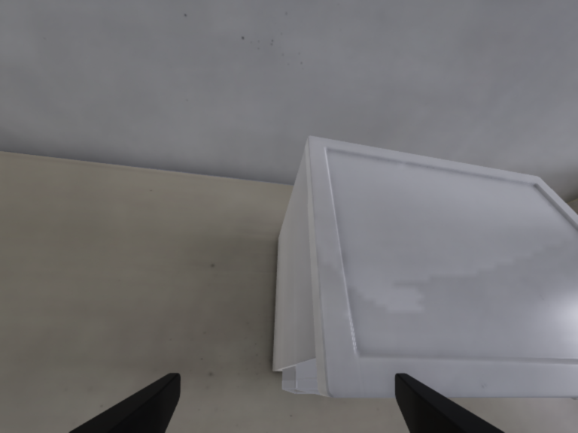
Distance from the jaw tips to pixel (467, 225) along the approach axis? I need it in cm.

13.6cm

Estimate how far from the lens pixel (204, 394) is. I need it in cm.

28.4cm

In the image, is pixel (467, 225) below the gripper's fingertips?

no

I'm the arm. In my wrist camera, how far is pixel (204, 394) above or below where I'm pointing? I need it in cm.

15.6cm down

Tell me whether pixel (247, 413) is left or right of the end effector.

left

